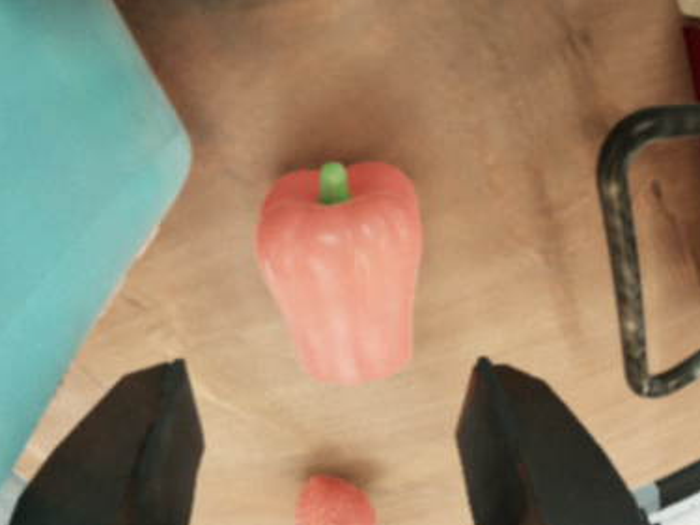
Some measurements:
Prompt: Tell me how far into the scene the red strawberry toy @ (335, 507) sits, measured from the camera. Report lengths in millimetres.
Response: 197

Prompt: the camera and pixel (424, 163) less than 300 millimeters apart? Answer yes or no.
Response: yes

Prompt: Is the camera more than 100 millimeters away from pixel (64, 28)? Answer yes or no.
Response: no

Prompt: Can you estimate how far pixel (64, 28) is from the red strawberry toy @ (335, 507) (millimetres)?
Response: 201

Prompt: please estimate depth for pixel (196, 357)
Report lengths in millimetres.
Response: 182

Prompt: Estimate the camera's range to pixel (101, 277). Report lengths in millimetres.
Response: 61

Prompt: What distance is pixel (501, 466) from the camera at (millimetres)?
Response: 67

